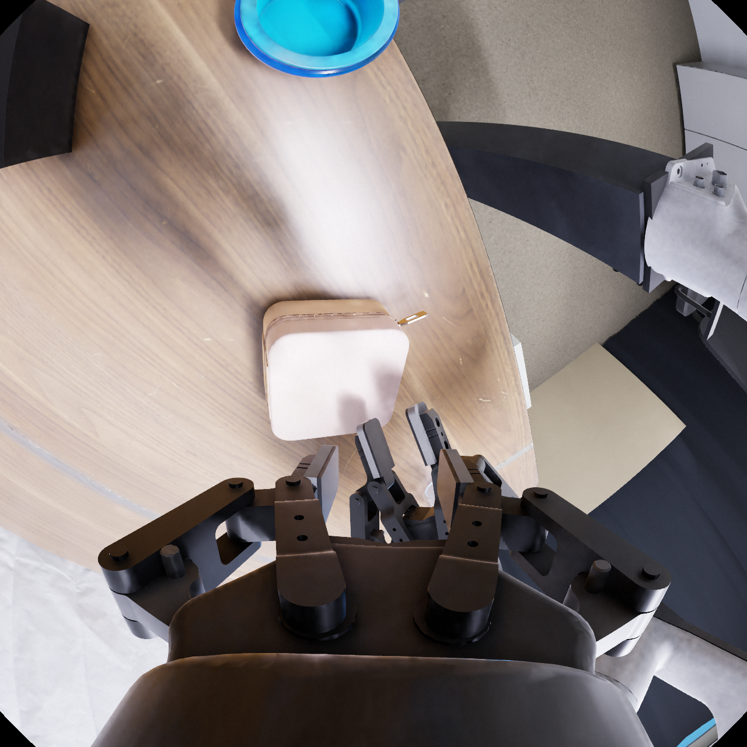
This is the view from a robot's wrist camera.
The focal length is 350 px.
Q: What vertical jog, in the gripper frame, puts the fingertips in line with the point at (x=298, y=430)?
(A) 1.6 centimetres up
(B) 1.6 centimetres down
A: (B) 1.6 centimetres down
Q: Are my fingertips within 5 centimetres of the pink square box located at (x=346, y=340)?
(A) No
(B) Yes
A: (A) No
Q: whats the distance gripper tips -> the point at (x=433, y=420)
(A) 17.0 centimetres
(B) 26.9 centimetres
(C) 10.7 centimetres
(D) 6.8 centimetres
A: (D) 6.8 centimetres
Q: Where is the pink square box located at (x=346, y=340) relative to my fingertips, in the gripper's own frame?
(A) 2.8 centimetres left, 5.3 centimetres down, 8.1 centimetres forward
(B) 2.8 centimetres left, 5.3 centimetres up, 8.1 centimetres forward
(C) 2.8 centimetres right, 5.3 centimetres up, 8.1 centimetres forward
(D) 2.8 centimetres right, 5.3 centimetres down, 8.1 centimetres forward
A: (B) 2.8 centimetres left, 5.3 centimetres up, 8.1 centimetres forward
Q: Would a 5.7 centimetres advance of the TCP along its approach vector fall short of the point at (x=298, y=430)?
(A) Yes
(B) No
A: (A) Yes
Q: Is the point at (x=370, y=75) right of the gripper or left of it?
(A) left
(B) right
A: (A) left
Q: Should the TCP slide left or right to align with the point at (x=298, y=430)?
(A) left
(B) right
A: (A) left
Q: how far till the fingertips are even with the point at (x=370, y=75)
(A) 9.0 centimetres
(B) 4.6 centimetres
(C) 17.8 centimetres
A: (B) 4.6 centimetres
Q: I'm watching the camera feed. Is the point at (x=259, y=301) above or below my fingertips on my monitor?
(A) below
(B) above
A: (B) above
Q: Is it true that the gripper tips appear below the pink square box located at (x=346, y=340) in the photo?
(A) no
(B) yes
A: (B) yes
